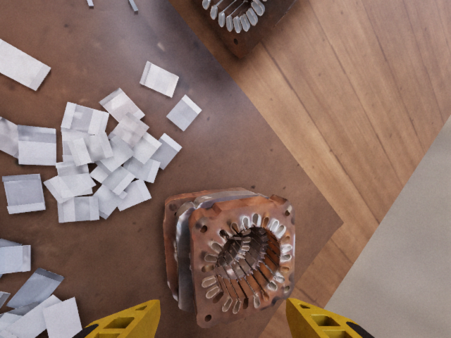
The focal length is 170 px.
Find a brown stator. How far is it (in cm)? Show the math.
Position in the image: (221, 293)
Endpoints: (240, 198), (247, 316)
Apparent span = √((247 - 240)² + (316 - 198)²) = 118 px
Physical span ≈ 12.1 cm
Depth = focal length × physical span / apparent span = 170 × 12.1 / 118 = 17.4 cm
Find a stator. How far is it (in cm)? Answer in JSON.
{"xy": [187, 208], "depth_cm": 16.5}
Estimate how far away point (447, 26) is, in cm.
39.0
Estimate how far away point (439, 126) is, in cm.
41.9
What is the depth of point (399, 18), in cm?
32.7
